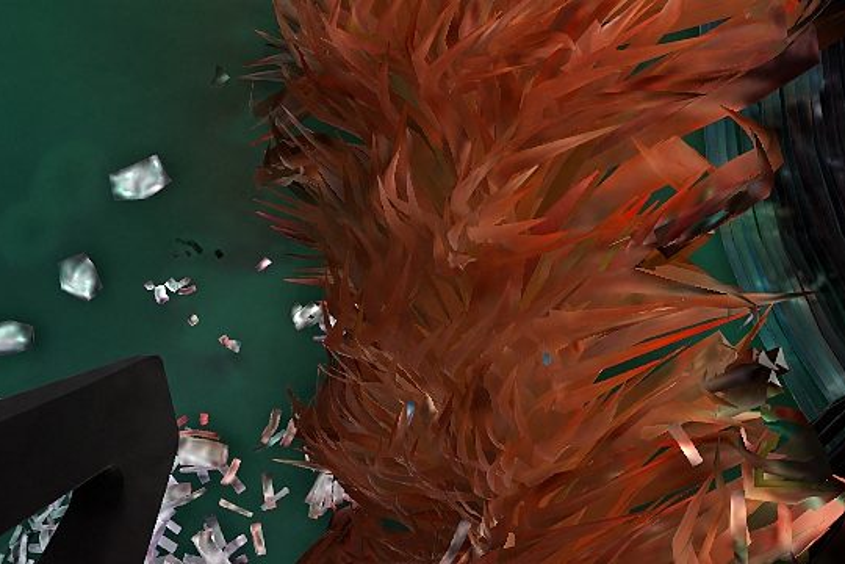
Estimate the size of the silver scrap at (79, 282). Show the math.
Physical span ≈ 1.5 cm
Edges: (70, 257), (87, 301)
Span in pixels = √((87 − 70)² + (301 − 257)²) = 47 px
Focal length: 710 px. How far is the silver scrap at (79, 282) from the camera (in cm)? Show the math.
Depth = focal length × physical span ÷ span in pixels = 710 × 1.5 ÷ 47 = 22.7 cm
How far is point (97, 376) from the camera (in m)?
0.08
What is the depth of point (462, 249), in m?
0.18
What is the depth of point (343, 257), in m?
0.20
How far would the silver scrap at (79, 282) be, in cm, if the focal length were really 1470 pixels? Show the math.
Depth = focal length × physical span ÷ span in pixels = 1470 × 1.5 ÷ 47 = 46.9 cm
